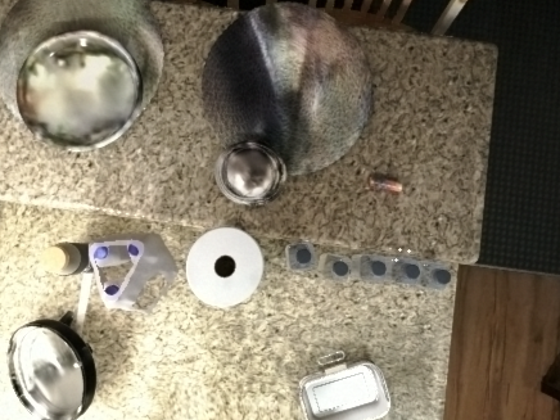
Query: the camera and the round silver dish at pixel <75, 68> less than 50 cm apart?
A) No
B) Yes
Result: A
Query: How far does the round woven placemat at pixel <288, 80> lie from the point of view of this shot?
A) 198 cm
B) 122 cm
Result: B
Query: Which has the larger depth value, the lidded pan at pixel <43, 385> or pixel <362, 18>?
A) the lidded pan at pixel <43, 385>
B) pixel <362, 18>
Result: B
